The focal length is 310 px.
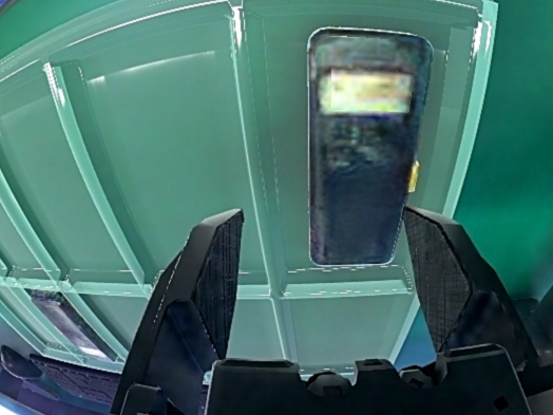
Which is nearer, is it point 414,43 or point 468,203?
point 414,43

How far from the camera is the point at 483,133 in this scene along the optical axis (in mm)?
122

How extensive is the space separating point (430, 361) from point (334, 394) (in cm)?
31.9

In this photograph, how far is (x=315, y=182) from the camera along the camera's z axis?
127mm

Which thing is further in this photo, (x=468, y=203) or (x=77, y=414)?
(x=77, y=414)

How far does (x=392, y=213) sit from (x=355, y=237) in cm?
2.2

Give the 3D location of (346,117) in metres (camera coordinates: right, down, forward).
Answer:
(0.026, -0.034, 0.109)

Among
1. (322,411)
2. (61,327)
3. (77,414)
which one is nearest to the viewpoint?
(322,411)

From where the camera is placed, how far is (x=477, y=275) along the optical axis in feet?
0.184

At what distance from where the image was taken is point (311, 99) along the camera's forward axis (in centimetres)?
10.7

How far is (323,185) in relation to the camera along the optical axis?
0.128 meters

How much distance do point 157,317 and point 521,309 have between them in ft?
0.828

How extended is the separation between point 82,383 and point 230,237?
48.0cm

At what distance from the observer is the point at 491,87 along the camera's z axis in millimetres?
108

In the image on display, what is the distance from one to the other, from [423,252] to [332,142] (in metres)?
0.055

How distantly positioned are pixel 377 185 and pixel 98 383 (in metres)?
0.462

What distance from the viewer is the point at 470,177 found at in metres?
0.138

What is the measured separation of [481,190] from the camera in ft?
0.464

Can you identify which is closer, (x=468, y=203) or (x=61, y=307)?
(x=468, y=203)

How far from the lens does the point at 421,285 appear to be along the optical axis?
0.084 metres

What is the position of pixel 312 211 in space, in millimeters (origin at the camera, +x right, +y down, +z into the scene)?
(16, 2, 137)

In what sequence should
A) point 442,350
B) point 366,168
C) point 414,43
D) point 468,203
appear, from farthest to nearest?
point 468,203 → point 366,168 → point 414,43 → point 442,350

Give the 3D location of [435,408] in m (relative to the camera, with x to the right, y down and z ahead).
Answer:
(0.015, 0.019, 0.022)
